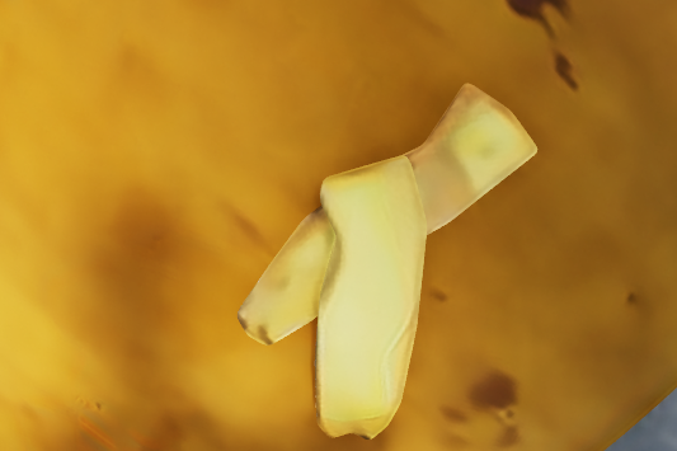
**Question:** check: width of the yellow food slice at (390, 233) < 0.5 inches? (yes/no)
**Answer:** No.

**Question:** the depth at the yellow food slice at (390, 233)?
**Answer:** 4.6 inches.

